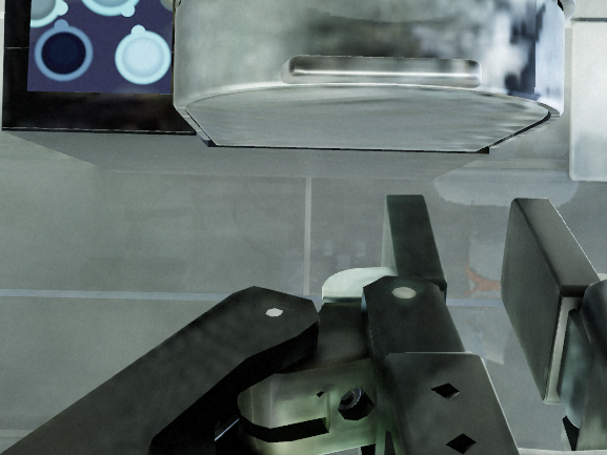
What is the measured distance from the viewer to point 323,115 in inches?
11.14

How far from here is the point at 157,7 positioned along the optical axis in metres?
0.344

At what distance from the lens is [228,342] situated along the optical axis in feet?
0.371

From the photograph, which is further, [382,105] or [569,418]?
[382,105]

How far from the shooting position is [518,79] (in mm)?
238

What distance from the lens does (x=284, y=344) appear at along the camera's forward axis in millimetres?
114

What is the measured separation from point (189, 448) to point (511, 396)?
57.1 centimetres

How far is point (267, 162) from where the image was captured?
0.462m

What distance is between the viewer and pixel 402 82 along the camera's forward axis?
0.733 feet

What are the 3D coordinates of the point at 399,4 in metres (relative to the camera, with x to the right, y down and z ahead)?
(0.024, -0.057, 0.225)

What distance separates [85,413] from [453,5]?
6.43 inches

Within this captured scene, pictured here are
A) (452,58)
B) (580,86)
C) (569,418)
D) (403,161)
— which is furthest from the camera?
(580,86)

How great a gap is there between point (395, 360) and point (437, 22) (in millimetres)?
144

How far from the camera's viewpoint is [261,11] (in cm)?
23.4

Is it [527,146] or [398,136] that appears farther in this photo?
[527,146]

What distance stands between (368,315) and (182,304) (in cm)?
53.8

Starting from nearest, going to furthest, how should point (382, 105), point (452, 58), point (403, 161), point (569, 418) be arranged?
point (569, 418) < point (452, 58) < point (382, 105) < point (403, 161)

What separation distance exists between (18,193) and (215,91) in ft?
1.461

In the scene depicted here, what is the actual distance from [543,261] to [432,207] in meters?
0.502

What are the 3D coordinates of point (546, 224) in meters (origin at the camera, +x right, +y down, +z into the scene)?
(0.043, -0.001, 0.155)

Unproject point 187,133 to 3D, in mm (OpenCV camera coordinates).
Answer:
(-45, -37, 346)

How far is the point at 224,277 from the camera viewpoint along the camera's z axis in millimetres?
647

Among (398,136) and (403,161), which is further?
(403,161)
